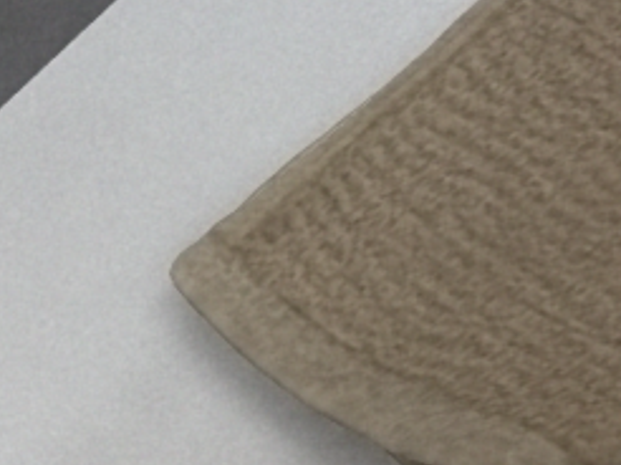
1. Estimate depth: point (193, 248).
31 cm from the camera.
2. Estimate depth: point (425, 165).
31 cm from the camera.
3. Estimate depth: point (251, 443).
28 cm from the camera.
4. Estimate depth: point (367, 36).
36 cm from the camera.
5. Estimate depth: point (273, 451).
28 cm from the camera.
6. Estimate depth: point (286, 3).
38 cm from the camera.
